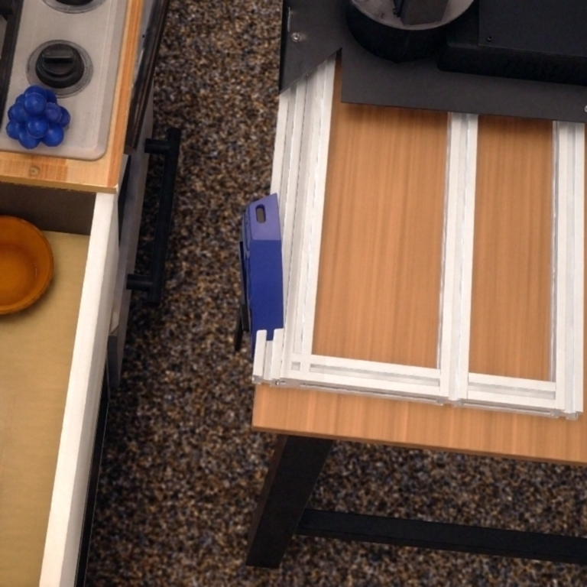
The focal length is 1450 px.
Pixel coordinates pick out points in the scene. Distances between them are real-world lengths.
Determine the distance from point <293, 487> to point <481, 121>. 34 cm
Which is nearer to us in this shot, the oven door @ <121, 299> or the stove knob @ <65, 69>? The stove knob
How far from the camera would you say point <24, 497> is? 106 cm
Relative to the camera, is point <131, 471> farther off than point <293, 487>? Yes
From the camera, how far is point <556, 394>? 102 cm
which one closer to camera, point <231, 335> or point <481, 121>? Point <481, 121>
